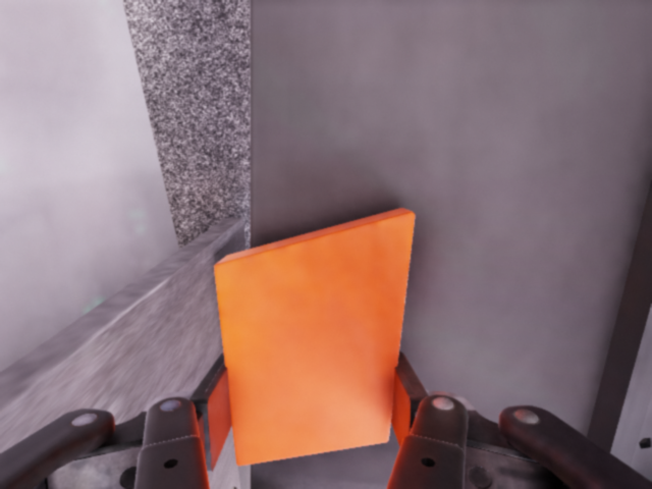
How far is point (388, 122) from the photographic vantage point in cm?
12.2

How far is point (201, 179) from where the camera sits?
930mm

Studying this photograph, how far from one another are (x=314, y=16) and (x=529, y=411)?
4.97 inches

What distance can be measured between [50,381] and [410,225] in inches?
13.55

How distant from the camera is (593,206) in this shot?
5.00 inches

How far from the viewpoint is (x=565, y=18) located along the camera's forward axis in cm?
11.2

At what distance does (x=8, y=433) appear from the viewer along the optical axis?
266mm

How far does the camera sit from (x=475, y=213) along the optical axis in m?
0.13

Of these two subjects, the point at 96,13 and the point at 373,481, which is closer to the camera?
the point at 373,481

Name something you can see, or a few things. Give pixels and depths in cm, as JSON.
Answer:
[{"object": "orange block", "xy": [348, 283], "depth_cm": 11.6}]

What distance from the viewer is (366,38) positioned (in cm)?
11.5

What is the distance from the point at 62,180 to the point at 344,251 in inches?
25.44

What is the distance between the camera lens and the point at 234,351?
121mm

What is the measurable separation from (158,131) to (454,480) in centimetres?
99.9

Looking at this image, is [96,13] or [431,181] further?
[96,13]

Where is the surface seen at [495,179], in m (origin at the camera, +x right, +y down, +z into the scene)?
(0.059, -0.022, 0.126)

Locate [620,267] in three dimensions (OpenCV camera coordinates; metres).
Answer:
(0.108, 0.008, 0.133)

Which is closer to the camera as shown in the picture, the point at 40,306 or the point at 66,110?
the point at 40,306
